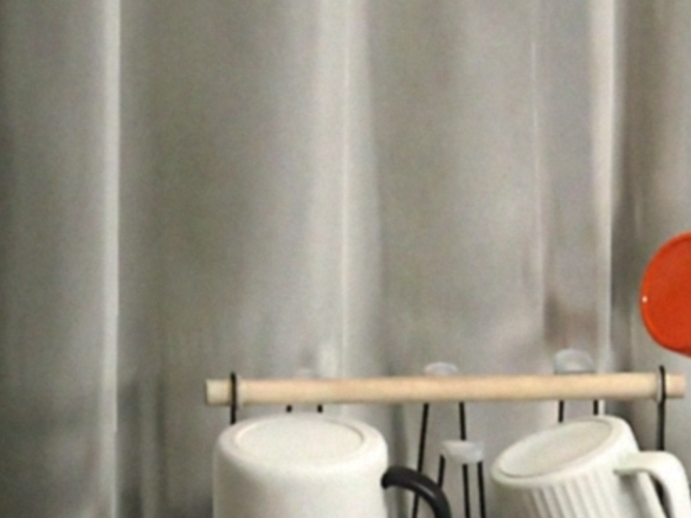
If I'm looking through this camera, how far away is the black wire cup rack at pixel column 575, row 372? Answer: 9 feet
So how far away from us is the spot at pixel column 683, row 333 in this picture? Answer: 9 feet
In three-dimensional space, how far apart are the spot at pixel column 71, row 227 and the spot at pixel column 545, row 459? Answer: 1 foot
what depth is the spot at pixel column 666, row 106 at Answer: 10 feet
